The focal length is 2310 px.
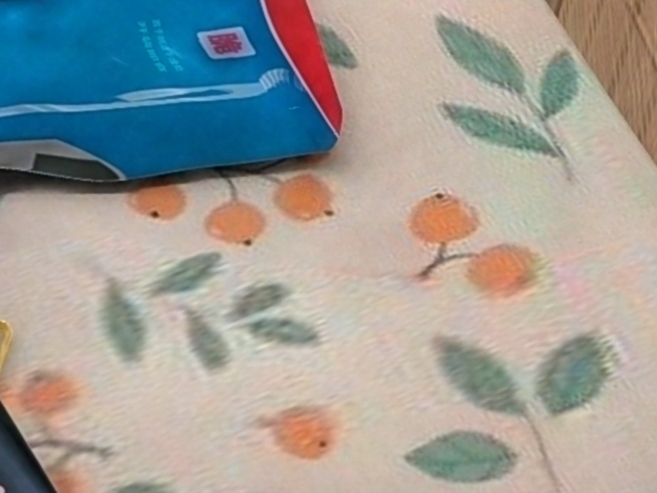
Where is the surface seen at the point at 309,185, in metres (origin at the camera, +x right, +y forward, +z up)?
(-0.007, 0.847, 0.022)

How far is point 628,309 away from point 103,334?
18.7 cm

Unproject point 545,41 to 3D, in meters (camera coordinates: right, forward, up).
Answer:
(0.084, 0.898, 0.079)

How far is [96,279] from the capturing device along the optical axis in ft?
2.672

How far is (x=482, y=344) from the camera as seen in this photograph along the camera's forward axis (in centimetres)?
81.3

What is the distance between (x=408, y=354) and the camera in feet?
2.651

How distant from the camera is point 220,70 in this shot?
83.2 cm

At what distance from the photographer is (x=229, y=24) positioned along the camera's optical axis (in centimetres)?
84.6

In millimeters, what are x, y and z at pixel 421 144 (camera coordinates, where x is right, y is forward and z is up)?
(35, 862, 38)

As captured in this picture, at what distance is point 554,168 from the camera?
0.862 meters

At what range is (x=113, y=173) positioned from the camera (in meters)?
0.829

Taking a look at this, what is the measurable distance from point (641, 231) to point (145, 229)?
181 mm

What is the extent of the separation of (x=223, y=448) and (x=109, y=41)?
0.160m

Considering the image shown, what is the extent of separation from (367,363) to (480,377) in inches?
1.56

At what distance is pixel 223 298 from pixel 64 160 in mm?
76

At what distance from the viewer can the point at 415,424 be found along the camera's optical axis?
0.792 m

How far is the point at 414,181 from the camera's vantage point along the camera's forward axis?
33.55 inches
